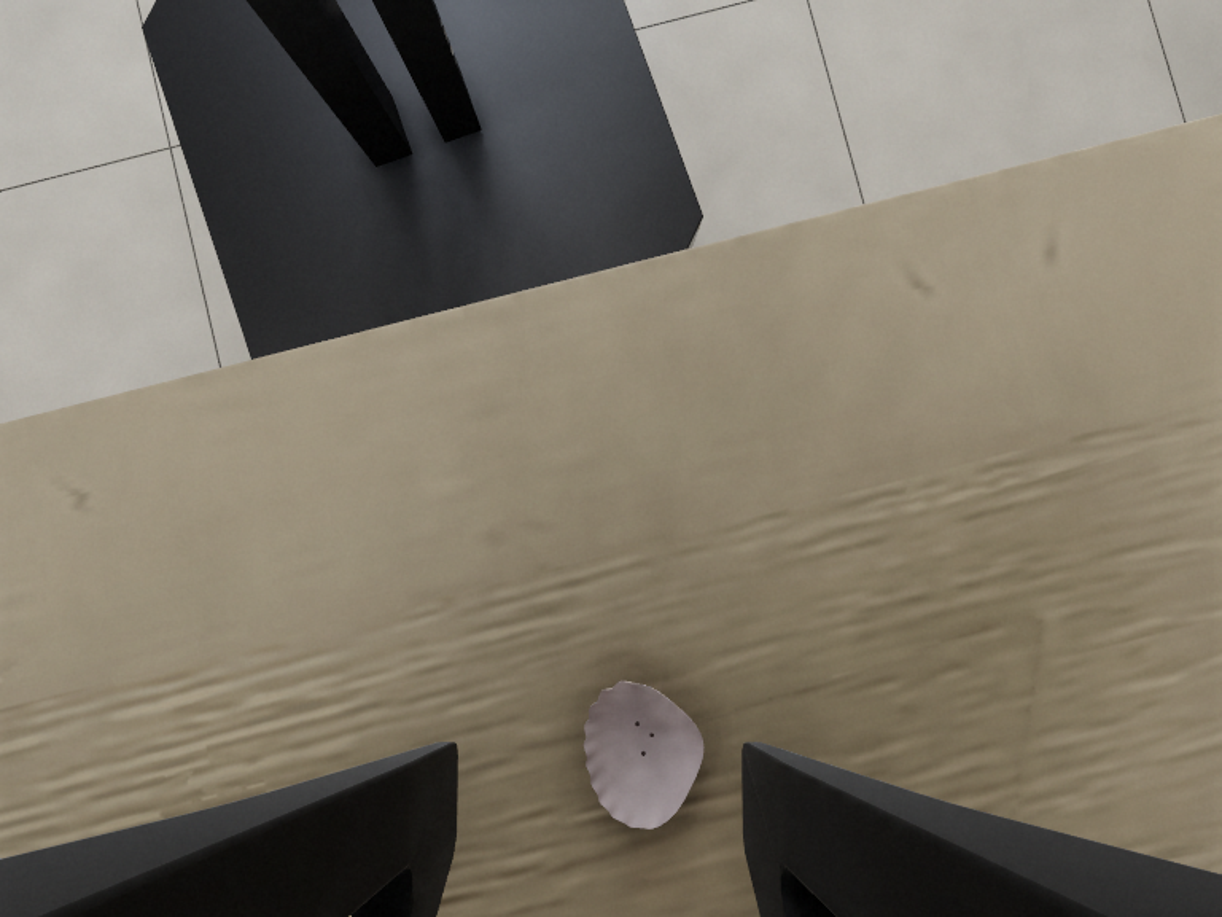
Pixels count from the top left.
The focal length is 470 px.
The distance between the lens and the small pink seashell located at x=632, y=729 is 10 cm.
